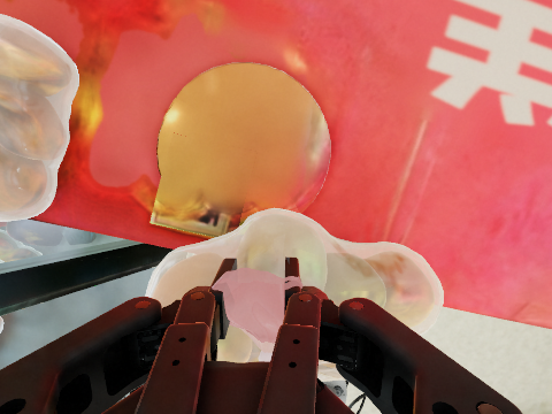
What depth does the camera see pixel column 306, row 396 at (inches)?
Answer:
The camera is 2.8 in from pixel column 306, row 396.
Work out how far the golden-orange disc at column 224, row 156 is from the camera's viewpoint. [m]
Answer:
0.295 m or so.
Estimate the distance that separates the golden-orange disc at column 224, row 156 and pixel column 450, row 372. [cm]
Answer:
Somewhere around 25.0 cm.
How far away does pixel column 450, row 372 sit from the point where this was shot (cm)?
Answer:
Approximately 8.1 cm.
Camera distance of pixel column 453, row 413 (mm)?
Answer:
It's roughly 71 mm from the lens.
